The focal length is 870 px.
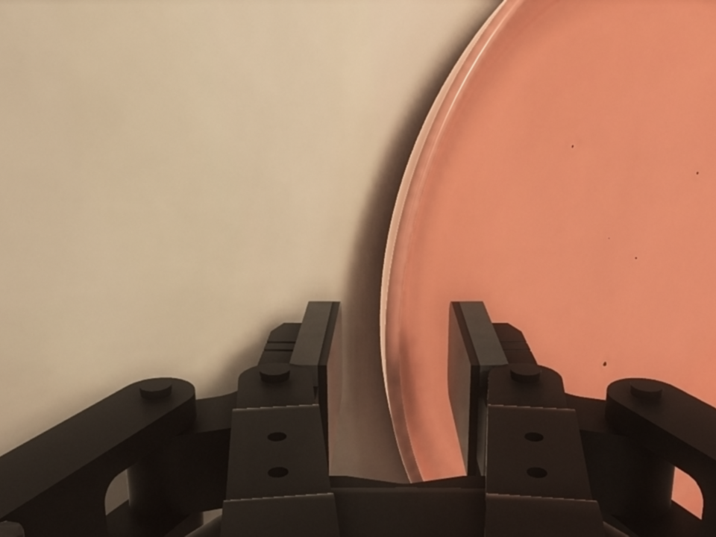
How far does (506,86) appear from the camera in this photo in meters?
0.217

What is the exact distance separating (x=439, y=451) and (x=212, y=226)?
0.291 ft

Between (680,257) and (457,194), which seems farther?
(680,257)

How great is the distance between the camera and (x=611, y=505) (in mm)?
138

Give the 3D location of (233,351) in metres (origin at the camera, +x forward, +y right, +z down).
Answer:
(0.202, -0.029, 0.019)

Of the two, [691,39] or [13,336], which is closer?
[13,336]

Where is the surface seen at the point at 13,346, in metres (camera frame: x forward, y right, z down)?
(0.176, -0.069, 0.016)

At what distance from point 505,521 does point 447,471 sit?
14.7 cm

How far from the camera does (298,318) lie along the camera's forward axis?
0.209 meters

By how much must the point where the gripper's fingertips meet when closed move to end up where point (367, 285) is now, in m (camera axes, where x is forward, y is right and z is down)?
(0.034, -0.006, -0.014)

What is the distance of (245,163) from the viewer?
0.192 meters

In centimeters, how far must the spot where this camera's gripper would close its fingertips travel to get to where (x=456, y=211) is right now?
5.2

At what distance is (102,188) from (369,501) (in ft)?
0.319

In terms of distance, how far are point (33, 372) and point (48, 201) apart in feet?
0.116

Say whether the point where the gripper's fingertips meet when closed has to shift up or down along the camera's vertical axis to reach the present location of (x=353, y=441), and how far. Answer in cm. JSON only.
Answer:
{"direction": "down", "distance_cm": 2.6}

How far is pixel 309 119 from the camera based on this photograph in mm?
197

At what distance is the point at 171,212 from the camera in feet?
0.611

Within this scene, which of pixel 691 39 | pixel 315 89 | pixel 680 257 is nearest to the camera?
pixel 315 89

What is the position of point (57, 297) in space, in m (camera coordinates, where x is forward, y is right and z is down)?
(0.178, -0.061, 0.006)

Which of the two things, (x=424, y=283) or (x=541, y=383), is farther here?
(x=424, y=283)

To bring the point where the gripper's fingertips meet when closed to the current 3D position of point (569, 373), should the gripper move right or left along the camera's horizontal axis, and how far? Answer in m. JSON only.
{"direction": "right", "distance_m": 0.054}

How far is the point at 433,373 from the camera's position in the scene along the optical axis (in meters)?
0.228

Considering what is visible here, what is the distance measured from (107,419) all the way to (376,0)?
0.115 m

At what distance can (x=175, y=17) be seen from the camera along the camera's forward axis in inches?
6.94

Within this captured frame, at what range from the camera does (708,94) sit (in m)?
0.257

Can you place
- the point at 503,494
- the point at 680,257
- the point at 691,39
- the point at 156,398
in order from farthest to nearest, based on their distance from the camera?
1. the point at 680,257
2. the point at 691,39
3. the point at 156,398
4. the point at 503,494
